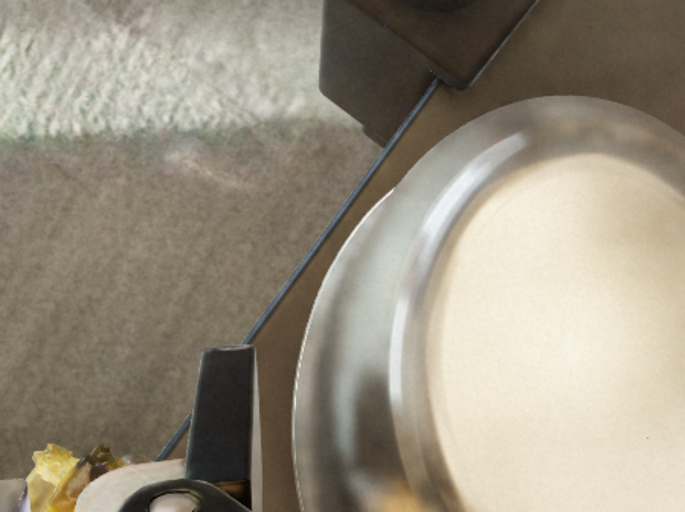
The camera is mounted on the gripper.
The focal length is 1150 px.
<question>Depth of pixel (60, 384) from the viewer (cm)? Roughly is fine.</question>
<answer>96 centimetres</answer>
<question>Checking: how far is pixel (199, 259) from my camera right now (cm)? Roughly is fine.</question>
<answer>98 centimetres</answer>
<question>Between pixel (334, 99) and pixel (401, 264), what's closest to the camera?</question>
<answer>pixel (401, 264)</answer>
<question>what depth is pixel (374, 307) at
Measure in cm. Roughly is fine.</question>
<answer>15 centimetres</answer>
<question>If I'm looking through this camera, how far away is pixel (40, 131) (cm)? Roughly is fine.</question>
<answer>99 centimetres</answer>
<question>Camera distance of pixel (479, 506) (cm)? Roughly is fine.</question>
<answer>14 centimetres</answer>
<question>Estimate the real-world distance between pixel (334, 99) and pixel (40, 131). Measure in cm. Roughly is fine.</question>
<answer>77 centimetres</answer>
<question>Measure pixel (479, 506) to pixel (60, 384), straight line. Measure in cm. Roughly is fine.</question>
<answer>86 centimetres</answer>
